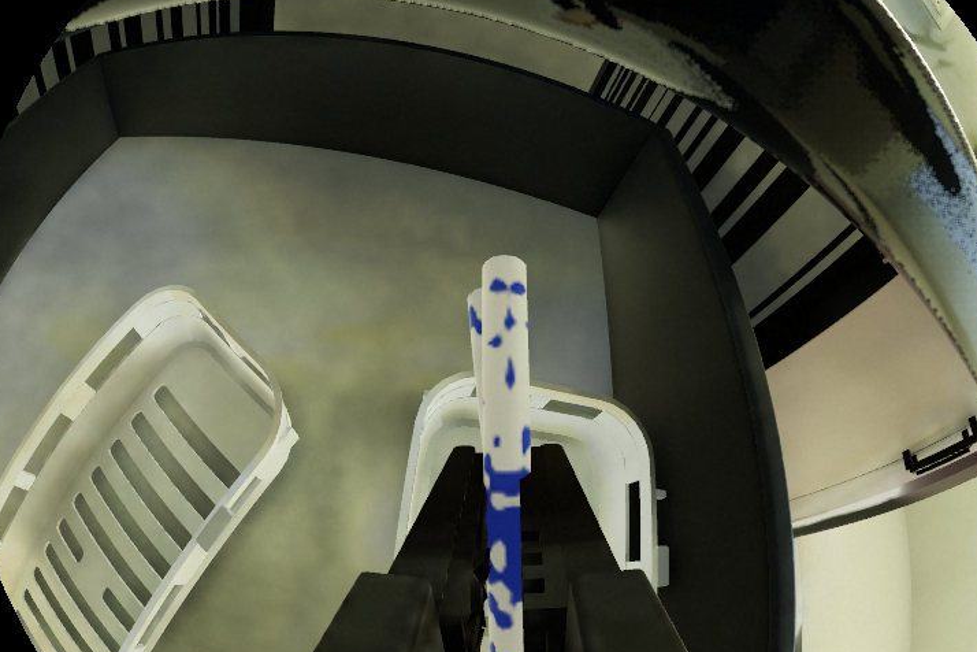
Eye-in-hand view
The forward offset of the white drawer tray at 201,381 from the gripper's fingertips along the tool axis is 0.084 meters.
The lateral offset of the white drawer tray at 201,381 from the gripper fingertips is 0.154 meters to the left.
